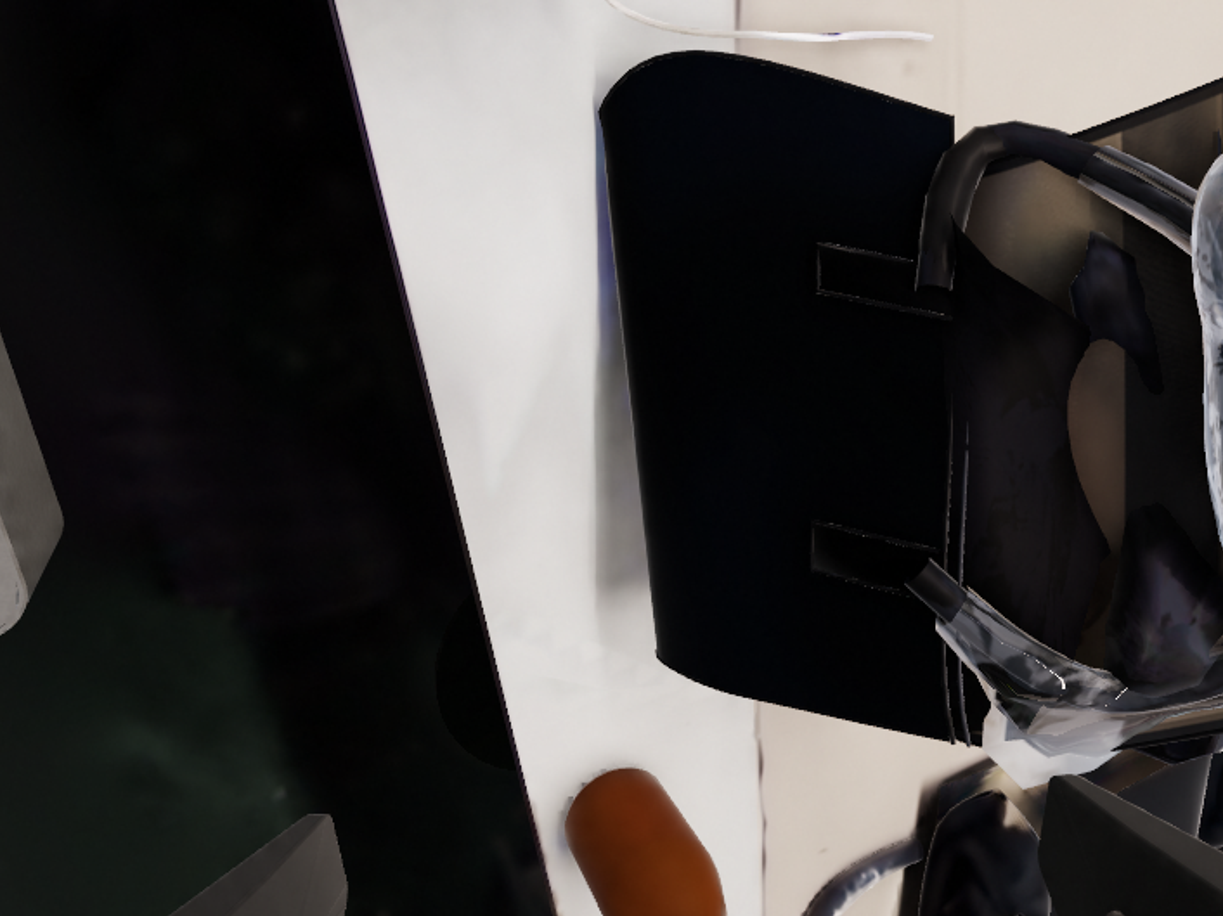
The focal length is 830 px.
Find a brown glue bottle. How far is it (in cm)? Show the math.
Pixel: (662, 890)
Opposite edges: (597, 904), (696, 836)
Size in the image = √((696 − 597)² + (904 − 836)²) = 120 px
Actual size ≈ 5.9 cm
Distance from the camera = focal length × actual size / size in the image = 830 × 5.9 / 120 = 40.8 cm
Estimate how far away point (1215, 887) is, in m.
0.072
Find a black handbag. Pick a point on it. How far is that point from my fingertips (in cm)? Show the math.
Where the fingertips would meet: at (683, 834), depth ≈ 10.5 cm
Black handbag: at (938, 335), depth ≈ 29.1 cm
Forward = object depth − fingertip depth = 29.1 − 10.5 = 18.6 cm
Right of the fingertips ≈ 10.3 cm
Down from the fingertips ≈ -9.3 cm
Distance = √(forward² + right² + down²) = √(18.6² + 10.3² + (-9.3)²) = 23.2 cm
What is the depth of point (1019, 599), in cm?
27.3
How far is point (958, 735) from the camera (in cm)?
31.5
